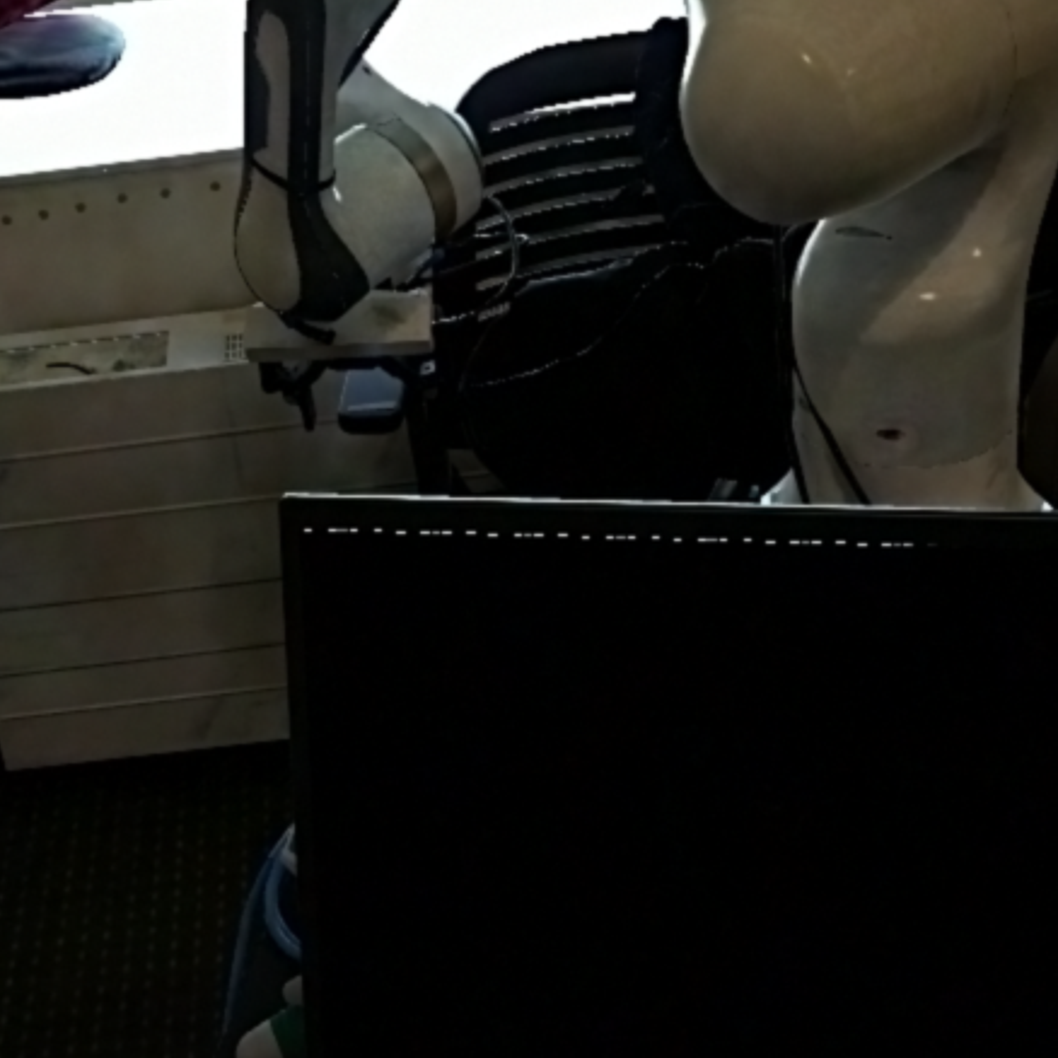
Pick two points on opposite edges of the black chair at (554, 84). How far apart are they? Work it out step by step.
Physical size ≈ 7.5 cm
Endpoints: (546, 46), (565, 134)
Size in pixels = √((565 − 546)² + (134 − 46)²) = 90 px
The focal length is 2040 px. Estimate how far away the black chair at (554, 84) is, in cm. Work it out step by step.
Distance = focal length × physical size ÷ size in pixels = 2040 × 7.5 ÷ 90 = 170.0 cm
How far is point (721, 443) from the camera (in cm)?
170.3
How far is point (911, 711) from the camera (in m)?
0.672
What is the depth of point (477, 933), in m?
0.729
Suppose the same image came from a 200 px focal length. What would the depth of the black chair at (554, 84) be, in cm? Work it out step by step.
Distance = focal length × physical size ÷ size in pixels = 200 × 7.5 ÷ 90 = 16.7 cm
